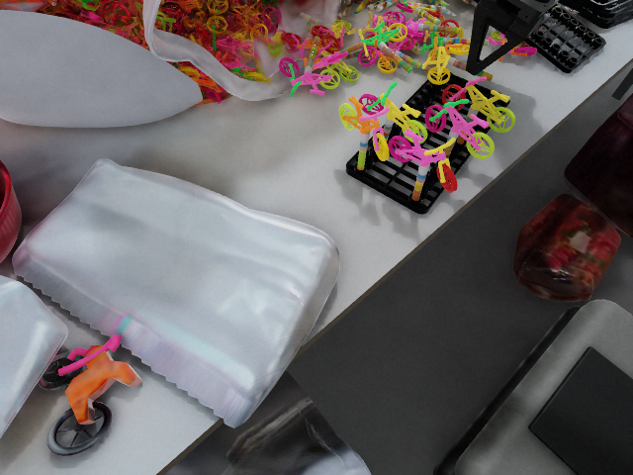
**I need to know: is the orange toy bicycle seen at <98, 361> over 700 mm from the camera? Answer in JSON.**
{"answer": false}

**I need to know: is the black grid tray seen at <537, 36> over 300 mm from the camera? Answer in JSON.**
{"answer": true}

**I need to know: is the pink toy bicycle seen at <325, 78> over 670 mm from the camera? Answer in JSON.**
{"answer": false}

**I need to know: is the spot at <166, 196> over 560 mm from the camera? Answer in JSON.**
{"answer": false}

